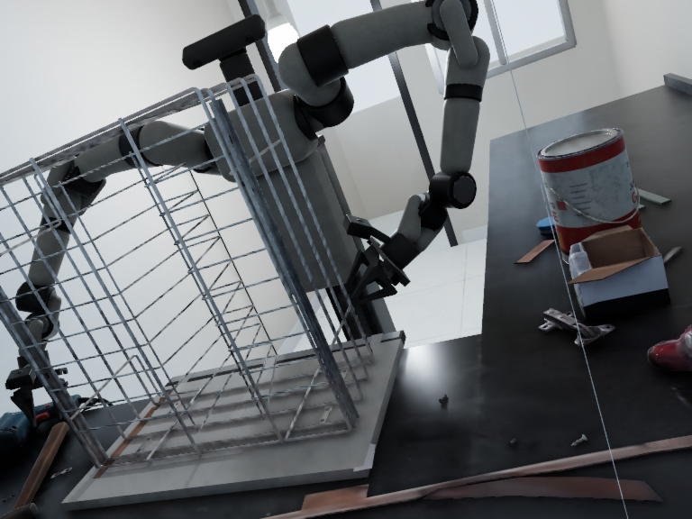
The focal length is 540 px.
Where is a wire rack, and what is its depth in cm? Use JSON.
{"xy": [215, 436], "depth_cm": 87.7}
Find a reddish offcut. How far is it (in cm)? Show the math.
Location: (575, 490)
Edge pixels: (450, 488), (651, 488)
Size in pixels = 651 − 450 = 201 px
Real size ≈ 20.4 cm
Distance from the camera = focal length × real size ÷ size in pixels = 540 × 20.4 ÷ 201 = 54.8 cm
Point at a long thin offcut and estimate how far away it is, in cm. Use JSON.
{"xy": [310, 513], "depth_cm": 65.6}
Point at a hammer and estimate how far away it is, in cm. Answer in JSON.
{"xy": [44, 456], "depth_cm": 103.2}
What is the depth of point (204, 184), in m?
2.748
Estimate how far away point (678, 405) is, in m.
0.609
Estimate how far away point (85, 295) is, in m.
1.901
